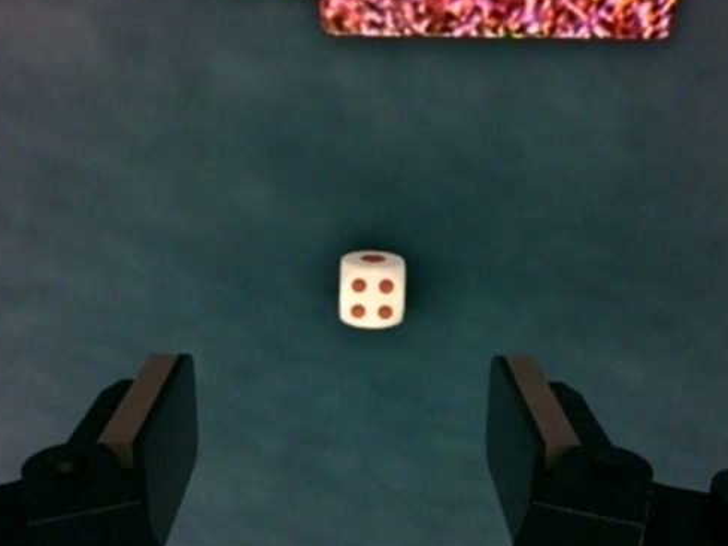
Please identify which of the spot at <551, 473> and the spot at <139, 363> is nearest the camera. -> spot at <551, 473>
The spot at <655, 446> is further than the spot at <616, 5> by how much? Report lengths in centimetres. Leave out the unit. -> 4.0
What is the depth value of the white die near <361, 303>? Report lengths in centimetres. Leave out the unit. -> 22.6
